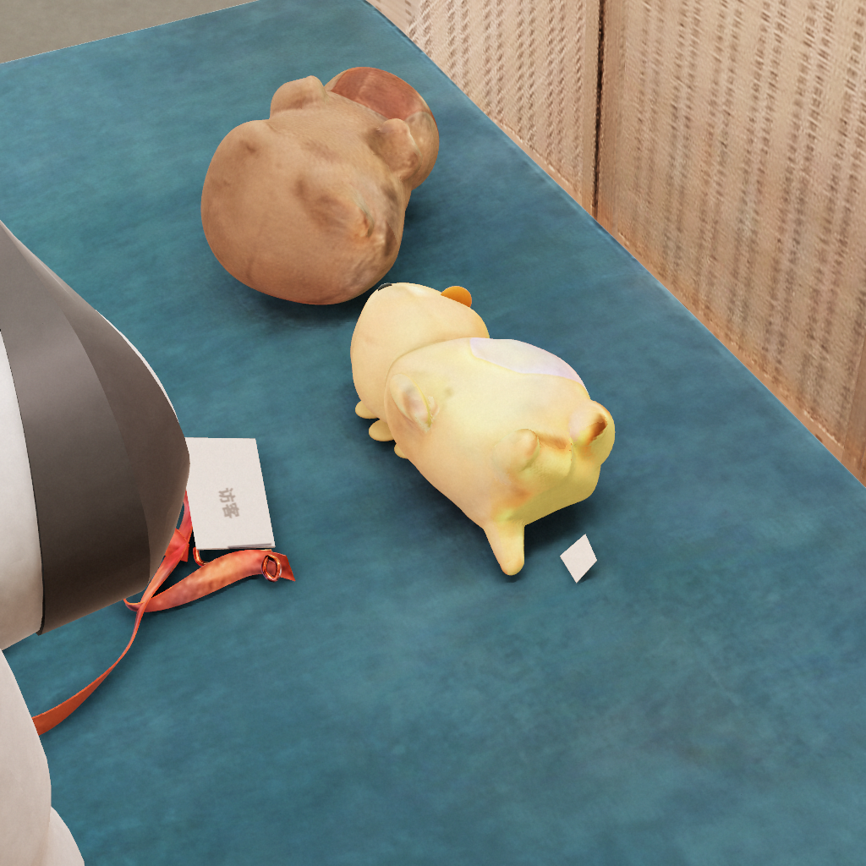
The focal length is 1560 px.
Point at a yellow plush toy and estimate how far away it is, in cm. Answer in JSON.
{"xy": [465, 388], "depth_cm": 91.5}
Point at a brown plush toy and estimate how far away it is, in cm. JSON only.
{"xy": [337, 176], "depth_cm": 106.5}
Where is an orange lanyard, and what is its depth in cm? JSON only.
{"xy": [238, 514], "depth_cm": 96.1}
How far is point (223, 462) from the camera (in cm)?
98.7
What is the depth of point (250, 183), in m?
1.063
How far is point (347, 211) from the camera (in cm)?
105.8
